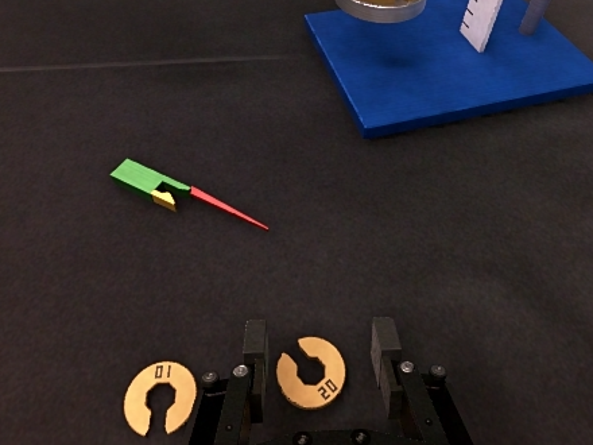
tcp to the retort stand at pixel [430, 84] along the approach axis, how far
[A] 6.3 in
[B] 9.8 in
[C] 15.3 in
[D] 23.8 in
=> [A]
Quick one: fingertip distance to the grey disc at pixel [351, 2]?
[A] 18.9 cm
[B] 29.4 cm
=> [A]
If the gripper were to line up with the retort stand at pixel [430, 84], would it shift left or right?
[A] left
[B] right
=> [B]
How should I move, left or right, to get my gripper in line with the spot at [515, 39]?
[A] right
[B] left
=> [A]
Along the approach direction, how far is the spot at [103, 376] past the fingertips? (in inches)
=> 0.5 in
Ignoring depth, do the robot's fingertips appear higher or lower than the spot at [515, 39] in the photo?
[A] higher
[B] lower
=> [B]
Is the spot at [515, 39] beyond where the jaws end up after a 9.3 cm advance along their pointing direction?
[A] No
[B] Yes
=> [B]
